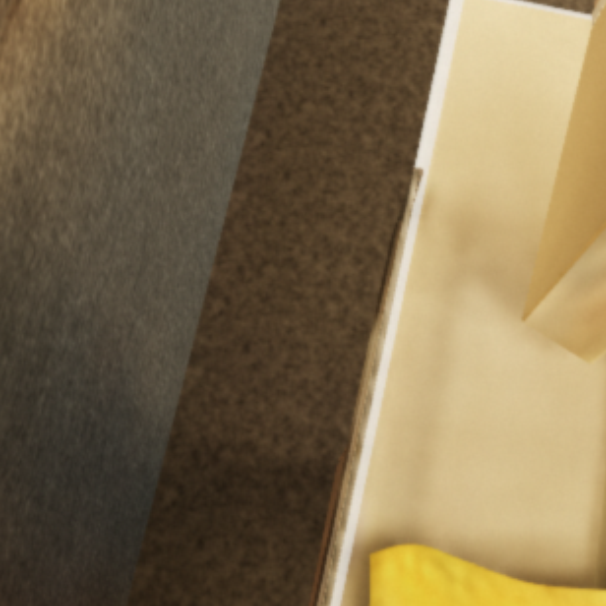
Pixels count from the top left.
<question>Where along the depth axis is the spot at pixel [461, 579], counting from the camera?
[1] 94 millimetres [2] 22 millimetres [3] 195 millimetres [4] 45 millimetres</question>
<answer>[3] 195 millimetres</answer>
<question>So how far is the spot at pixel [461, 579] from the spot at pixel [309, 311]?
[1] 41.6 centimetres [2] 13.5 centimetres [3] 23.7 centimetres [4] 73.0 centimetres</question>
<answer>[4] 73.0 centimetres</answer>
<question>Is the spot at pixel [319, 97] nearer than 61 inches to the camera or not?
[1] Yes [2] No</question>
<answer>[1] Yes</answer>
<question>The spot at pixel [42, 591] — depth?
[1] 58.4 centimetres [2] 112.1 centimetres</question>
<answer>[1] 58.4 centimetres</answer>
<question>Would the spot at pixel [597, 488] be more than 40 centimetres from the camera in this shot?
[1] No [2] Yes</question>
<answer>[1] No</answer>
